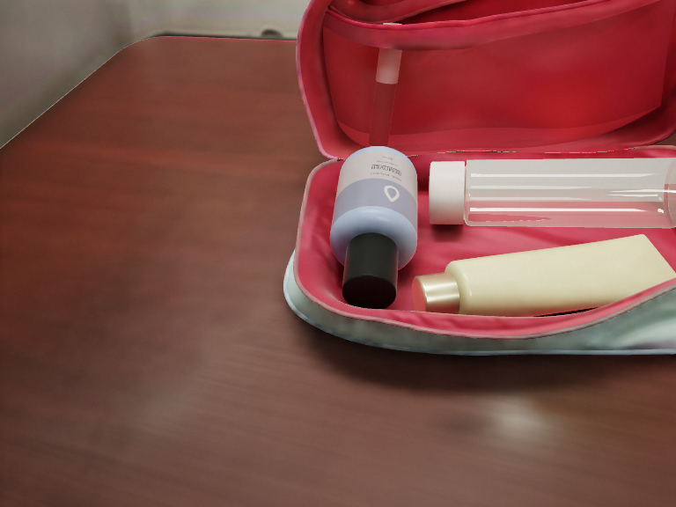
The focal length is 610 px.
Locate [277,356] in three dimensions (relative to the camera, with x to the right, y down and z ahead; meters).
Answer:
(-0.030, 0.051, 0.303)

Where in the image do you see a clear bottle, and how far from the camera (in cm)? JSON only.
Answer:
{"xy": [605, 189], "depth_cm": 31.2}

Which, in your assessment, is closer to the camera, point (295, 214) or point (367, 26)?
point (367, 26)

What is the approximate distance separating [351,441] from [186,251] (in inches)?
6.49

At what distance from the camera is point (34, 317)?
34.3cm

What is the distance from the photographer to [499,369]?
0.283m

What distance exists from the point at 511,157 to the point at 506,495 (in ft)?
0.652

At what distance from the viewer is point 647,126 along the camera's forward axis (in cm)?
37.0

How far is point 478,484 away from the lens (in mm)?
245

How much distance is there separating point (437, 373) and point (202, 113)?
30.5cm

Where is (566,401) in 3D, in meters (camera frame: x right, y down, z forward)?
(0.100, 0.065, 0.267)

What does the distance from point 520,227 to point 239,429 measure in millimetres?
188

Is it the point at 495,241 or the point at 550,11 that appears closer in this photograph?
the point at 550,11

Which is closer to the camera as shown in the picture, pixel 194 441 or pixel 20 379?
pixel 194 441

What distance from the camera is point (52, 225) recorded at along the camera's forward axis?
40.3 centimetres

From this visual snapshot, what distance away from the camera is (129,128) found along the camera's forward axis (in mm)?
484

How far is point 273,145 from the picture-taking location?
443mm

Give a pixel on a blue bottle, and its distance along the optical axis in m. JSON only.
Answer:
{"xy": [385, 174], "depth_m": 0.321}

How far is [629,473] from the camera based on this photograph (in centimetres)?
24.1
